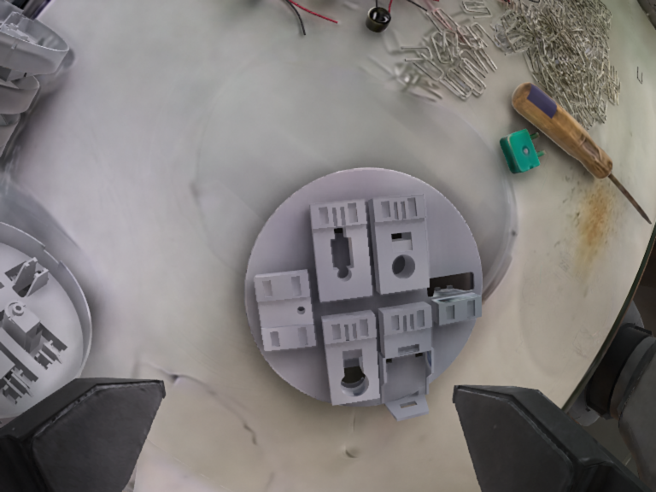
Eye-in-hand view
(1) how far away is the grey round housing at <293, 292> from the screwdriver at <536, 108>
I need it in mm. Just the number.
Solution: 150
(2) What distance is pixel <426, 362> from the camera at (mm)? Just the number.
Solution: 136
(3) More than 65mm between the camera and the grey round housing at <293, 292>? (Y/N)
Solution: Y.
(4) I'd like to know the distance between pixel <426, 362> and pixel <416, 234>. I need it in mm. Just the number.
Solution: 58
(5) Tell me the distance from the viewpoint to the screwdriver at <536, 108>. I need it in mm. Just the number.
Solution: 134
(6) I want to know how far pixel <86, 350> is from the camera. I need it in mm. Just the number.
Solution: 108
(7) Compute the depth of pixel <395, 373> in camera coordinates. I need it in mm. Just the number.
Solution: 136
